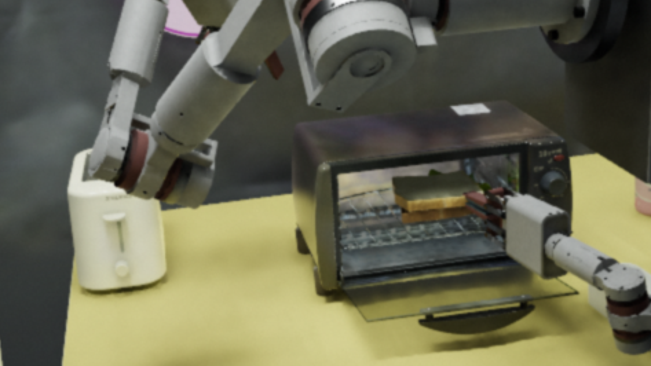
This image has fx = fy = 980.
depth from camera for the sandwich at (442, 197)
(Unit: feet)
About 4.6 feet.
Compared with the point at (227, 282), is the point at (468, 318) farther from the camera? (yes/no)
no
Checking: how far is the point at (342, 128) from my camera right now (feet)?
4.9 feet.
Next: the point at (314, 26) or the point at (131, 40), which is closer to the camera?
The point at (314, 26) is in front.
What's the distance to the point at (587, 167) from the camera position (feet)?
Maybe 6.2 feet.
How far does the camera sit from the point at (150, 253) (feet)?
Depth: 4.8 feet.
